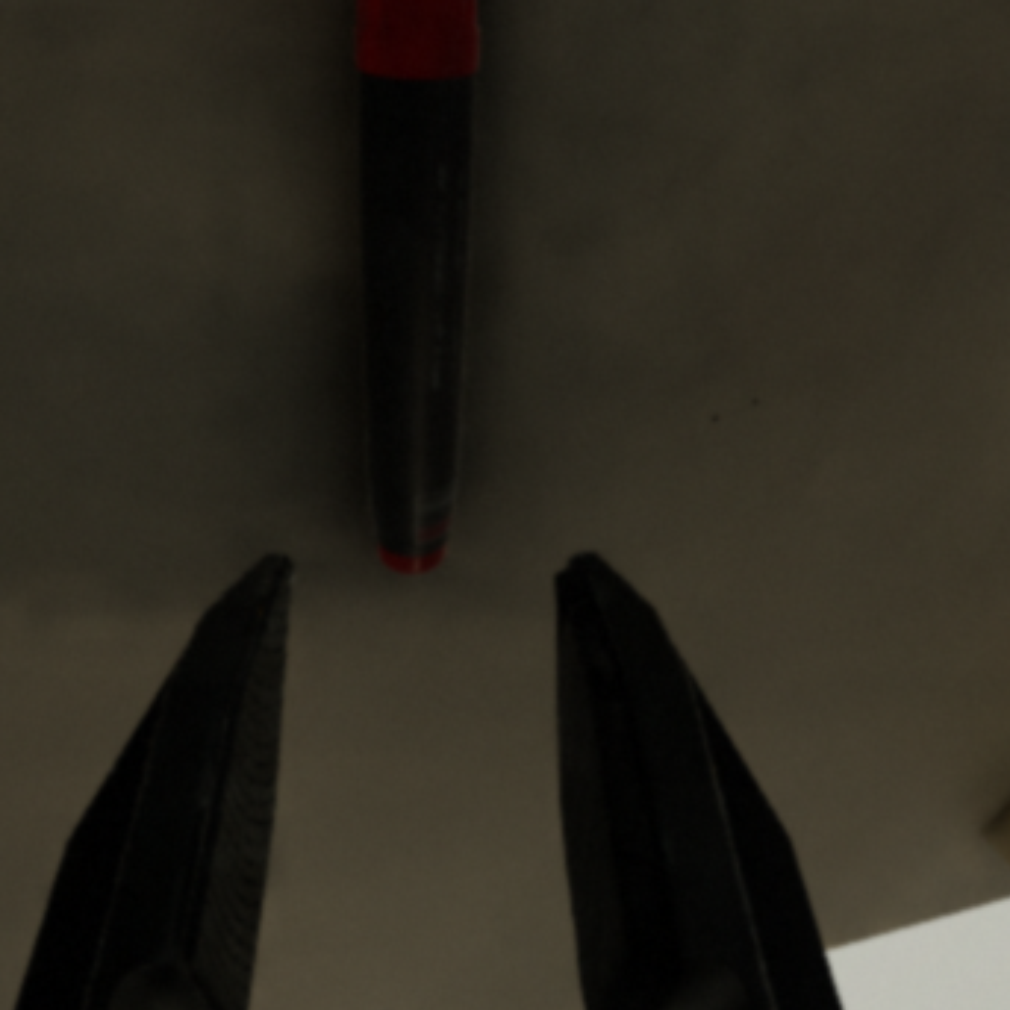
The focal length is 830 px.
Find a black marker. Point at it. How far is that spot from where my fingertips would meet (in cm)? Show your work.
Where the fingertips would meet: pixel (423, 577), depth ≈ 11.5 cm
Black marker: pixel (431, 239), depth ≈ 12.9 cm
Forward = object depth - fingertip depth = 12.9 - 11.5 = 1.4 cm
Right of the fingertips ≈ 0.1 cm
Down from the fingertips ≈ -4.9 cm
Straight-line distance = √(forward² + right² + down²) = √(1.4² + 0.1² + (-4.9)²) = 5.1 cm
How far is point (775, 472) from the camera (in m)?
0.223
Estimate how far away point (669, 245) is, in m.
0.170
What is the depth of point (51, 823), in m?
0.195
